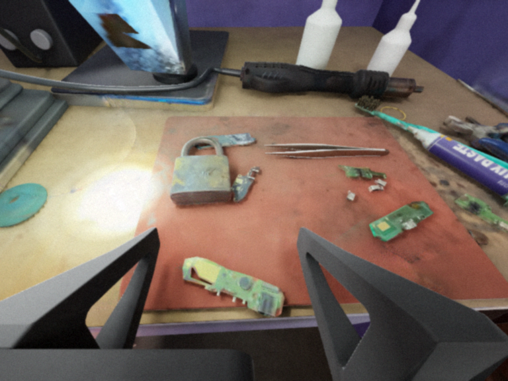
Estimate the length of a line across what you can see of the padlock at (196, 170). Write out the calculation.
Real size ~ 4.5 cm
Opposite edges: (173, 172), (229, 168)
Size in the image = sqrt((229 - 173)**2 + (172 - 168)**2) = 56 px
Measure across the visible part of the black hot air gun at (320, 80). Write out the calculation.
Real size ~ 25.6 cm
Opposite edges: (221, 73), (423, 88)
Size in the image = sqrt((423 - 221)**2 + (88 - 73)**2) = 203 px
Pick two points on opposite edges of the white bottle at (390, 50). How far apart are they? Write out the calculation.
Real size ~ 3.4 cm
Opposite edges: (378, 44), (402, 56)
Size in the image = sqrt((402 - 378)**2 + (56 - 44)**2) = 27 px
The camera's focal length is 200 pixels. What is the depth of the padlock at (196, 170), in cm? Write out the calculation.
Depth = focal length * real size / size in the image = 200 * 4.5 / 56 = 16.1 cm
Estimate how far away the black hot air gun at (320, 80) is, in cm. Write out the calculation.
Depth = focal length * real size / size in the image = 200 * 25.6 / 203 = 25.2 cm
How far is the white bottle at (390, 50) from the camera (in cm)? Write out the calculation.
Depth = focal length * real size / size in the image = 200 * 3.4 / 27 = 25.2 cm
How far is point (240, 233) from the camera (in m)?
0.150
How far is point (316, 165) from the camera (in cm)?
19.3
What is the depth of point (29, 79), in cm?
18.4
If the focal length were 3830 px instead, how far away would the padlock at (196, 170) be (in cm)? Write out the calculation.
Depth = focal length * real size / size in the image = 3830 * 4.5 / 56 = 307.8 cm
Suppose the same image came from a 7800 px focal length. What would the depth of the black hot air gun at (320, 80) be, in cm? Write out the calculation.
Depth = focal length * real size / size in the image = 7800 * 25.6 / 203 = 983.6 cm
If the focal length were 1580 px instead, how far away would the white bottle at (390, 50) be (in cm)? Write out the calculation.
Depth = focal length * real size / size in the image = 1580 * 3.4 / 27 = 199.0 cm
